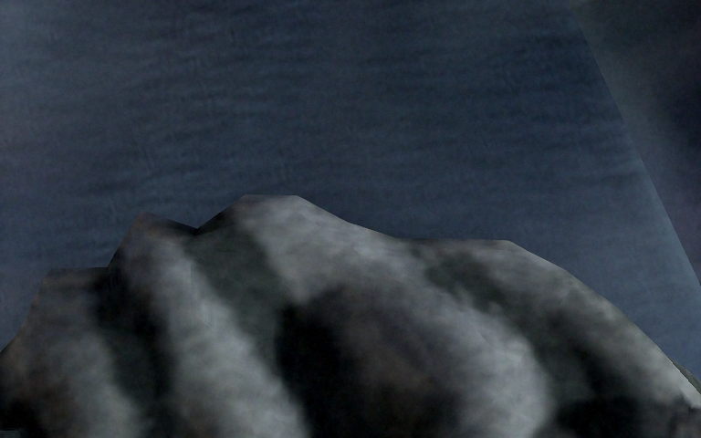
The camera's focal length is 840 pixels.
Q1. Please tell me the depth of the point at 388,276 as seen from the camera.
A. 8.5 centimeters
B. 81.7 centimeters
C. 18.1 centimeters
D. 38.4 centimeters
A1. A. 8.5 centimeters

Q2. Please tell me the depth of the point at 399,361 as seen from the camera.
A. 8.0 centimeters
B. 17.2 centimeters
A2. A. 8.0 centimeters

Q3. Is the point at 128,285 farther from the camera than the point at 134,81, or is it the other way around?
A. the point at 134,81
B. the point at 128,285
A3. A. the point at 134,81

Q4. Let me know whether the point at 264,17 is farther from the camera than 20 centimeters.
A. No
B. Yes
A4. A. No

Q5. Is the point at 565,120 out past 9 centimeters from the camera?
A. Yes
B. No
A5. A. Yes

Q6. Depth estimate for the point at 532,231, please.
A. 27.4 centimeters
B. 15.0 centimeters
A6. B. 15.0 centimeters

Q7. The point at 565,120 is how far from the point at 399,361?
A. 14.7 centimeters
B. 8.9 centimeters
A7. B. 8.9 centimeters

